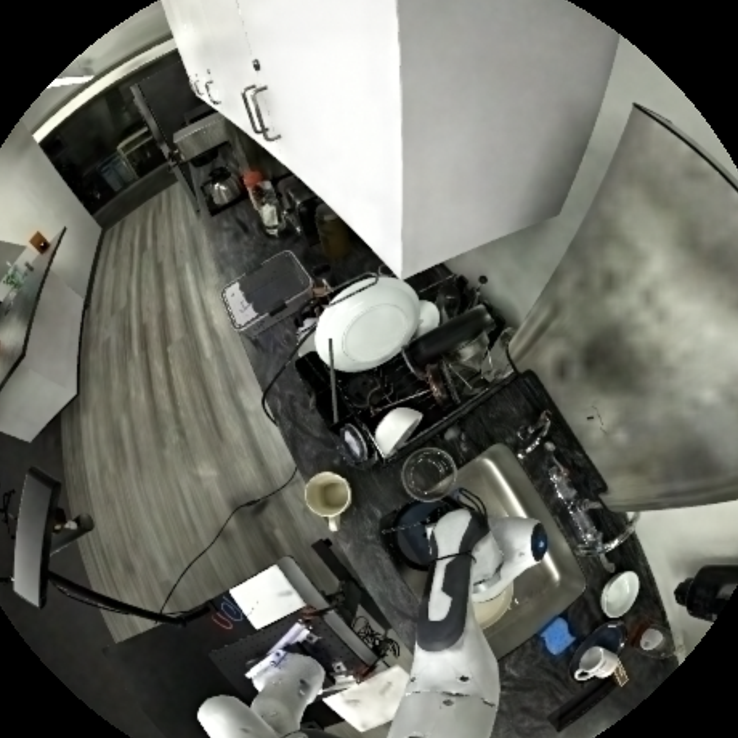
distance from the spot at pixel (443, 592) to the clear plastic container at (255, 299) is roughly 0.83 m
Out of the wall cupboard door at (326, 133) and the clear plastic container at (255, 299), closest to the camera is the wall cupboard door.
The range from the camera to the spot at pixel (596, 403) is 0.27 m.
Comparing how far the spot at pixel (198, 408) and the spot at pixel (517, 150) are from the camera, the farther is the spot at pixel (198, 408).
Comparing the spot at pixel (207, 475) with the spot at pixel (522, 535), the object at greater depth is the spot at pixel (207, 475).
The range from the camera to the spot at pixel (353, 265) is 0.94 m.
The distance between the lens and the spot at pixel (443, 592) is 0.28 m.
